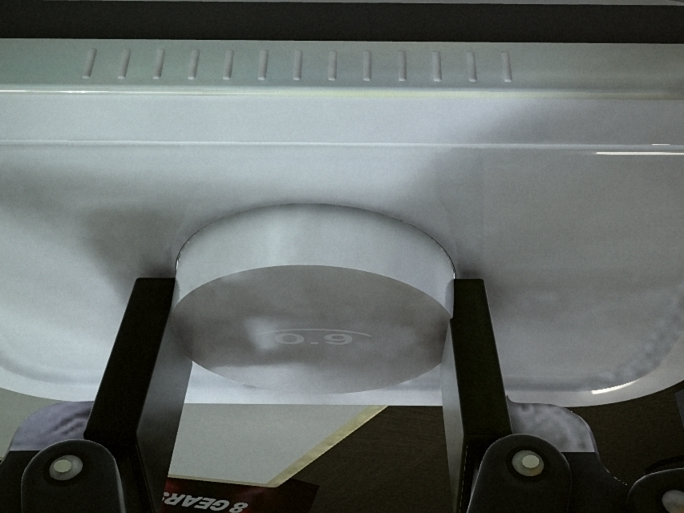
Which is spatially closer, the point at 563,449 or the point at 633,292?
the point at 563,449

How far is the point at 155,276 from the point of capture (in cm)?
15.1

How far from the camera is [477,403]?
12.3 cm

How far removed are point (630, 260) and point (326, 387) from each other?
0.204 feet

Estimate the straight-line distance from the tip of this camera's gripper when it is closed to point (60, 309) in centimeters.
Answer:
5.0

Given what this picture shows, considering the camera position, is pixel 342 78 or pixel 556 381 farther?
pixel 556 381

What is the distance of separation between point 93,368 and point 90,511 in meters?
0.083

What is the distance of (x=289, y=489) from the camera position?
1.648m

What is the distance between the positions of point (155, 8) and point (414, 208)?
0.048 m

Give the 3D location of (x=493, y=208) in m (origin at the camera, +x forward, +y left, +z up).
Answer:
(0.130, -0.024, 0.007)

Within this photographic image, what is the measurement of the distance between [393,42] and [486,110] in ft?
0.050

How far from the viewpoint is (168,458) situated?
14.0 cm

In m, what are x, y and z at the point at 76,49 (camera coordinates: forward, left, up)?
(0.111, 0.035, 0.027)

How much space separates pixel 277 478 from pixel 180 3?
0.358m

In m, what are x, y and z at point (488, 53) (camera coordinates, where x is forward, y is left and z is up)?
(0.109, -0.019, 0.027)

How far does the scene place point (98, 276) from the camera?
0.496 feet

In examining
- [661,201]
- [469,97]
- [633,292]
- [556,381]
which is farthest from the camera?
[556,381]

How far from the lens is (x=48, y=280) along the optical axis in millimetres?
153

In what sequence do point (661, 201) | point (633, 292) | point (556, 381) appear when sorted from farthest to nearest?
point (556, 381) > point (633, 292) > point (661, 201)

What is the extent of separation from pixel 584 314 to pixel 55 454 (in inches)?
3.84

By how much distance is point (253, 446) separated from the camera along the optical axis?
1.318ft

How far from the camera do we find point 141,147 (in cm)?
11.9

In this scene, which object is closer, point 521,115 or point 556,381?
point 521,115

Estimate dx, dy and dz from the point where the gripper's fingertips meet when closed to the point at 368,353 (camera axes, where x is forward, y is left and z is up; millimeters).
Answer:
(-5, -9, -7)

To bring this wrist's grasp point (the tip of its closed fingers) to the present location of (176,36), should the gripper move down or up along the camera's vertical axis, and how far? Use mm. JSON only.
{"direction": "up", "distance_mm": 41}

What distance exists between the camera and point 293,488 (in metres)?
1.653

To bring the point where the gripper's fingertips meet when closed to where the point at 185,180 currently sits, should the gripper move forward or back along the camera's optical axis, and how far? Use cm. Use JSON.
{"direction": "back", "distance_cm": 3.0}
